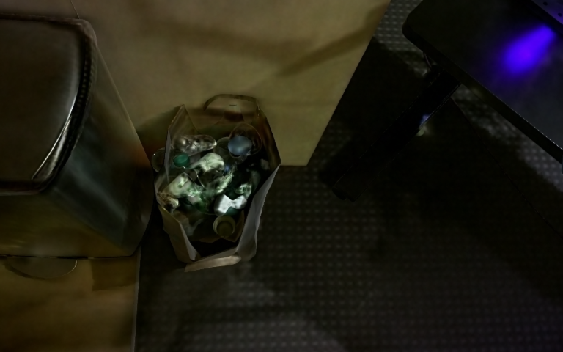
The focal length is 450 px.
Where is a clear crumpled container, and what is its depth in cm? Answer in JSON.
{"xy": [190, 142], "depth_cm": 99.2}
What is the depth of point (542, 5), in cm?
64.1
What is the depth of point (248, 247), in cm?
111.2
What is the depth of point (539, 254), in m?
1.327
